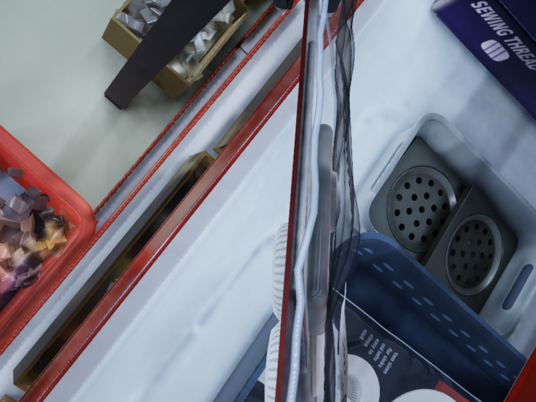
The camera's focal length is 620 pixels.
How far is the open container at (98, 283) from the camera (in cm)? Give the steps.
Physical span ≈ 34.5 cm
Opposite edges: (15, 385), (206, 151)
Apparent span = √((206 - 15)² + (385 - 151)²) = 302 px
Distance from the camera = focal length × physical span / apparent span = 620 × 34.5 / 302 = 70.8 cm
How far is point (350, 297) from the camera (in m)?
0.558
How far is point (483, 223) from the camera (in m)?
0.600
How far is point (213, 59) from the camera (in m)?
1.219
